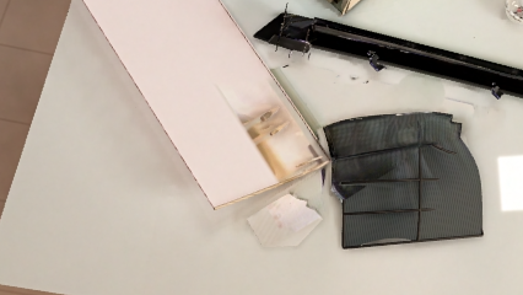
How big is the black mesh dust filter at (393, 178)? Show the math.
True span ≈ 31.8 cm
Endpoints: (331, 184), (478, 171)
Span in pixels = √((478 - 331)² + (184 - 171)²) = 148 px
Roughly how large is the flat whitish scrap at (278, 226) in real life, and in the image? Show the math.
True span ≈ 12.1 cm
Endpoints: (258, 239), (309, 209)
Span in pixels = √((309 - 258)² + (239 - 209)²) = 59 px
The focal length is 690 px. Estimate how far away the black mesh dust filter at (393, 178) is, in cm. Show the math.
Distance from the camera = focal length × true span / span in pixels = 690 × 31.8 / 148 = 148.3 cm
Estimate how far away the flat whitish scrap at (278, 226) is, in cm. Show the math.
Distance from the camera = focal length × true span / span in pixels = 690 × 12.1 / 59 = 141.5 cm
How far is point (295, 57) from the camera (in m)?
1.54
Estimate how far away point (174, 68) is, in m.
1.46
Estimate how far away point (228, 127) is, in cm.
143.1
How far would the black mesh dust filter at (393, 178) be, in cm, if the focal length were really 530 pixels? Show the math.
Distance from the camera = focal length × true span / span in pixels = 530 × 31.8 / 148 = 113.9 cm
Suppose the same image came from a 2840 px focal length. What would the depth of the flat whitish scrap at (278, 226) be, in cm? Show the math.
Distance from the camera = focal length × true span / span in pixels = 2840 × 12.1 / 59 = 582.4 cm
